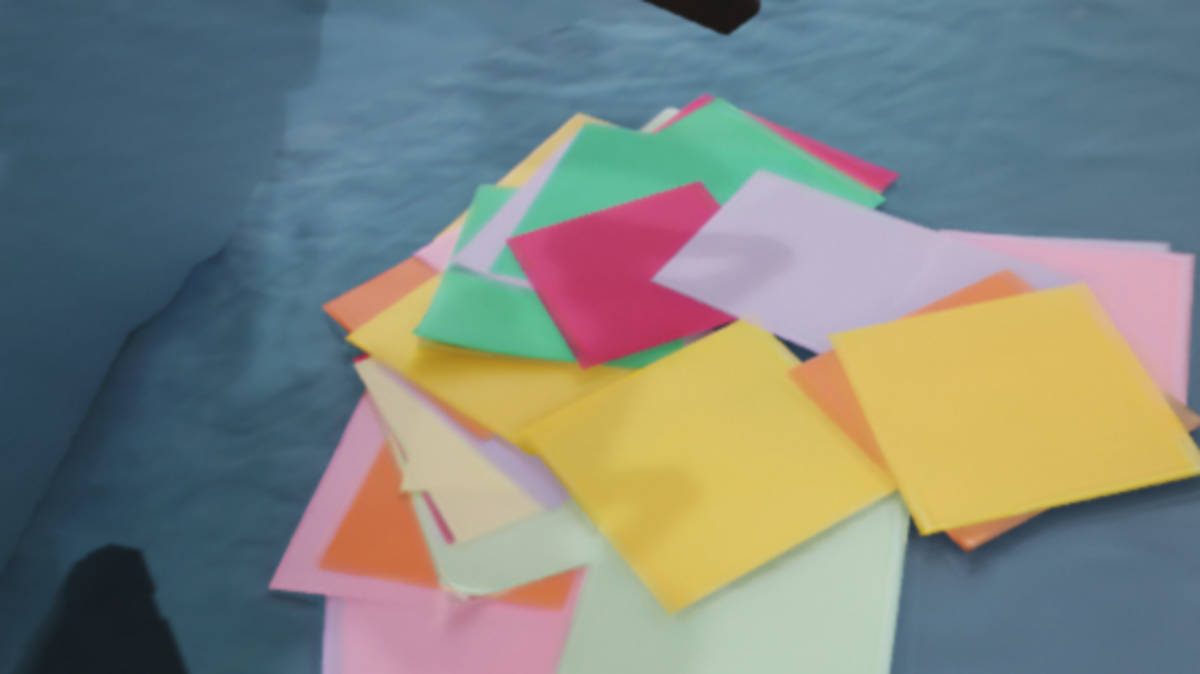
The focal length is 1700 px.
How far away from the viewer does the lilac square at (774, 254) sit? 55.9 cm.
Width of the yellow square at (997, 415) please. 8.7 cm.
Measure the straight-line distance from the yellow square at (997, 415) to the red square at (633, 317). 12.0 cm.
Say the depth of the red square at (633, 317). 53.9 cm.
